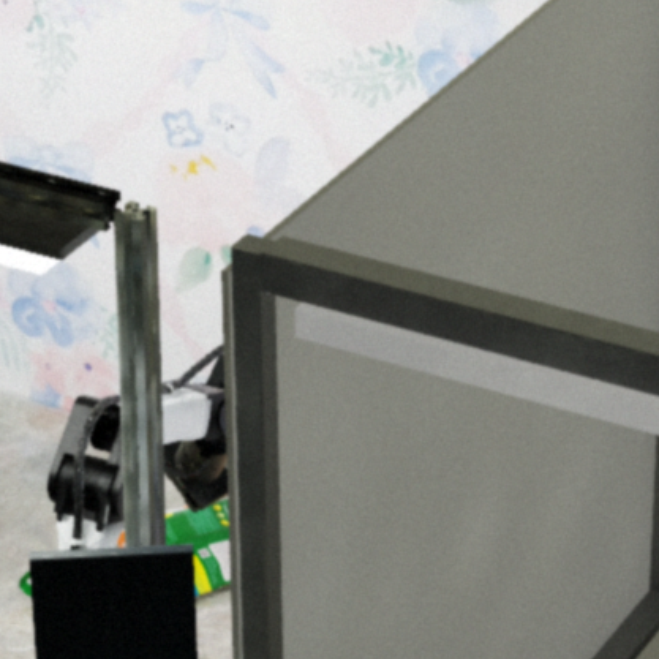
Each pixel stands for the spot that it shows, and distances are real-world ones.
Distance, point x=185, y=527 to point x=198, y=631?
0.5 ft.
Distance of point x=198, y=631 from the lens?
13.7 ft.
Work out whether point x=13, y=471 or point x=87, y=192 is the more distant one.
Point x=13, y=471.
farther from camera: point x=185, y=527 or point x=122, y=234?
Point x=185, y=527.
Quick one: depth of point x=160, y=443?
10.6 ft.
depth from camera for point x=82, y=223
10.2 ft.
